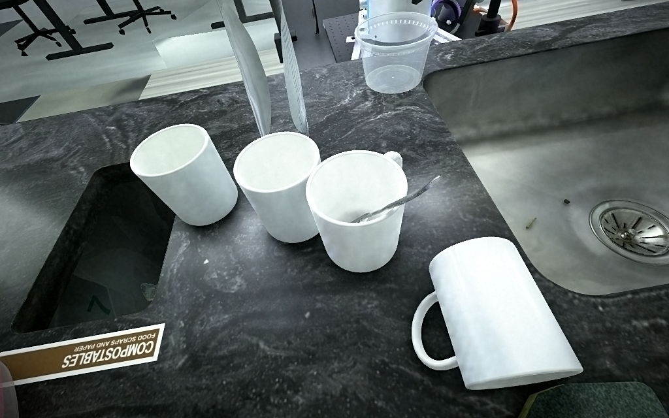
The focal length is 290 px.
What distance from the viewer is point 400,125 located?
40.2cm

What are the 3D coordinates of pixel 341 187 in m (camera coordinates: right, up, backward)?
(0.007, 0.021, -0.276)

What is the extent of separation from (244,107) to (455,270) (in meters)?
0.419

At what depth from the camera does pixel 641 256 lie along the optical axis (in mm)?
406

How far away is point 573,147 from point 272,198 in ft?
1.897

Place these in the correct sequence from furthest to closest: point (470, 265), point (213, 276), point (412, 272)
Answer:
point (213, 276) → point (412, 272) → point (470, 265)

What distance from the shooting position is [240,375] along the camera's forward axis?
0.236 metres

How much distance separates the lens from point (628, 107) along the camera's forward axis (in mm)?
567

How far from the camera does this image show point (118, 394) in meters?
0.238

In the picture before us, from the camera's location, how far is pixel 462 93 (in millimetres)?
514

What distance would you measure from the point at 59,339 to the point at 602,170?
0.771 meters

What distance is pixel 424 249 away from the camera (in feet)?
0.931

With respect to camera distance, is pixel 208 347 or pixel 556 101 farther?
pixel 556 101

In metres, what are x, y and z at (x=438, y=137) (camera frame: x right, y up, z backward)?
(0.137, 0.094, -0.379)

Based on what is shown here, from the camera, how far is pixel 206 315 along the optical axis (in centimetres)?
27.0

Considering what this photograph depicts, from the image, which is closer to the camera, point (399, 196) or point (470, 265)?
point (470, 265)

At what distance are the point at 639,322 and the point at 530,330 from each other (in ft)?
0.443
